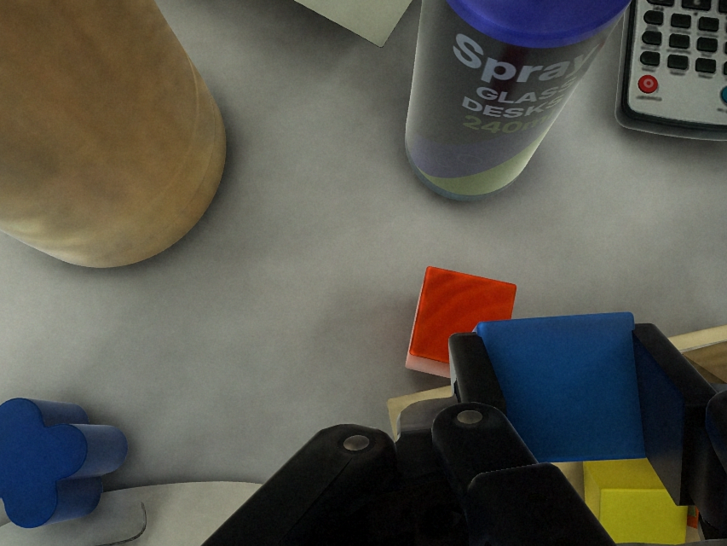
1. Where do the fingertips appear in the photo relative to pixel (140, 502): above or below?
above
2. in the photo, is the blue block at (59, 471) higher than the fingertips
no
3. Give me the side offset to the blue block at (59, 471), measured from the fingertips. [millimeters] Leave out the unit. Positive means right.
-143
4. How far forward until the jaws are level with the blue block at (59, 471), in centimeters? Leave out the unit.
6.5
